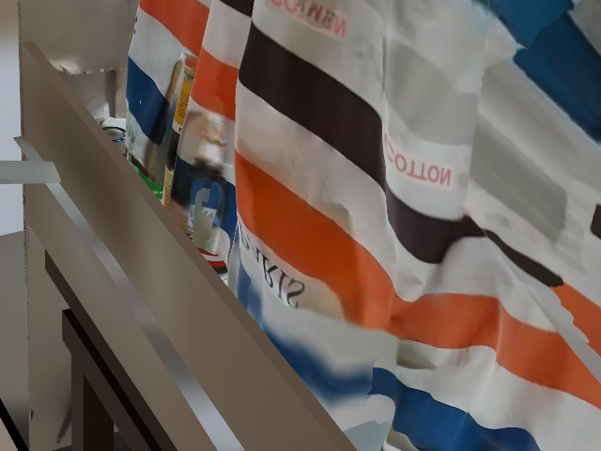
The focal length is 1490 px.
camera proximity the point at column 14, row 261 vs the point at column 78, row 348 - The point at column 78, row 348.
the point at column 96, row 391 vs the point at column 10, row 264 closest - The point at column 96, row 391.
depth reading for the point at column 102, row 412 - 7.4 ft.
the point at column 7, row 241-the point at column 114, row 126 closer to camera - The point at column 114, row 126.
